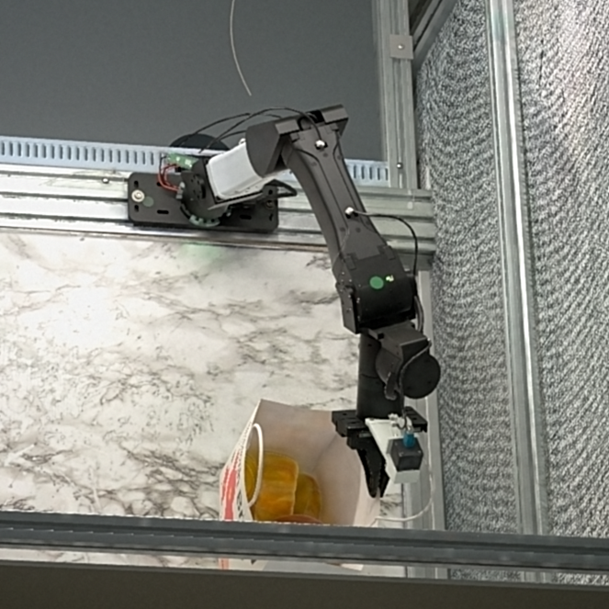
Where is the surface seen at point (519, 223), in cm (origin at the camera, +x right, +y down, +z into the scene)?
(26.0, -9.8, 415.2)

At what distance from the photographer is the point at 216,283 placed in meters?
4.464

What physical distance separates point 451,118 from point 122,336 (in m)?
0.526

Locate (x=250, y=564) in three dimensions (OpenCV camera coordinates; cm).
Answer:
(-6.4, 30.9, 407.1)

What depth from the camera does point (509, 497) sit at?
4.197m

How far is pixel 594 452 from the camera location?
385.2 centimetres

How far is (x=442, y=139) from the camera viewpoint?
14.938ft

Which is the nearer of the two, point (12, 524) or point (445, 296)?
point (12, 524)

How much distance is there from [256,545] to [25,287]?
3.764 ft

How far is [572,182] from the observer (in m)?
3.997

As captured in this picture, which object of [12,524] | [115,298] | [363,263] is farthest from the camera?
[115,298]

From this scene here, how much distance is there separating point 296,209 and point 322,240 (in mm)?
56

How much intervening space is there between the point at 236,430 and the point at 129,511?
0.183 metres

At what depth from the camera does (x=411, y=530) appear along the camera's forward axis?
132.69 inches

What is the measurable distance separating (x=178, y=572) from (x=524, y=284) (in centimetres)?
91.8

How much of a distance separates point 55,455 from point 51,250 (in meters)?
0.283

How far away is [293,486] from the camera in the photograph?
4.197m

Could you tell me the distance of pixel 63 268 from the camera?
14.512ft

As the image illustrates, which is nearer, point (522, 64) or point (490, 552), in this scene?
point (490, 552)

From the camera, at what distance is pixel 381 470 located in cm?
408.4

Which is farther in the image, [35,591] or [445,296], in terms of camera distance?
[445,296]

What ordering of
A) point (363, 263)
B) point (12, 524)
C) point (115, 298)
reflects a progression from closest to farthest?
point (12, 524)
point (363, 263)
point (115, 298)

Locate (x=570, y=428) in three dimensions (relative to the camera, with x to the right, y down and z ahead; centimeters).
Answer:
(30.6, 14.3, 395.1)
